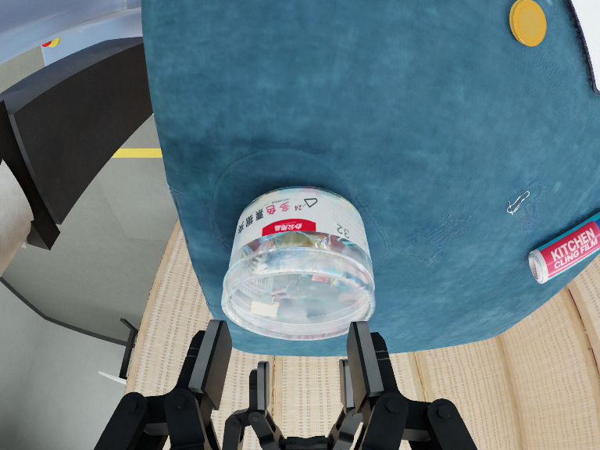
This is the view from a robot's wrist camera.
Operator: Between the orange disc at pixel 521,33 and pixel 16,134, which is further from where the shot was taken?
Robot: pixel 16,134
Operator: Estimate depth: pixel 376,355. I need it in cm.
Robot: around 9.5 centimeters
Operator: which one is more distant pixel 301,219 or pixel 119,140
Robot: pixel 119,140
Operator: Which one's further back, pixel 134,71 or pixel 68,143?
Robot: pixel 134,71
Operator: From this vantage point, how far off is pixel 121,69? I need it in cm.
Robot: around 26.0 centimeters
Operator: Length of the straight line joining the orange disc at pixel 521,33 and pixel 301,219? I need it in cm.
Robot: around 17.8 centimeters
